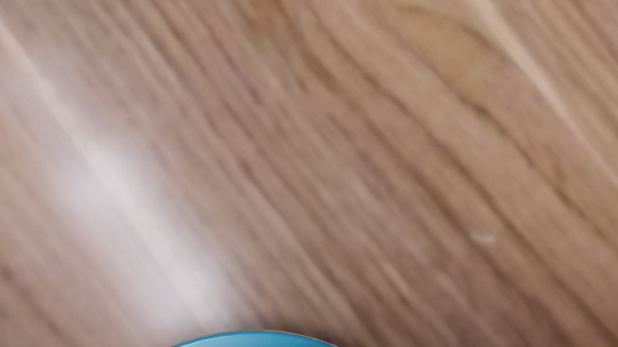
- Give the depth of the point at 361,251 relative to the camera. Answer in cm. Format: JSON
- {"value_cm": 14.0}
- Give an estimate of the distance between the point at 361,251 and the point at 92,314. Answer in cm. Format: JSON
- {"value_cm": 6.7}
- Can you tell how far the point at 372,128 is from the camera (cm)? Format: JSON
- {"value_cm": 14.5}
- Report the depth value at the point at 31,283. Answer in cm. Format: JSON
- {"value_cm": 12.8}
- how far is the point at 31,283 from the point at 372,128 in real life
Answer in cm. Format: JSON
- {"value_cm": 9.2}
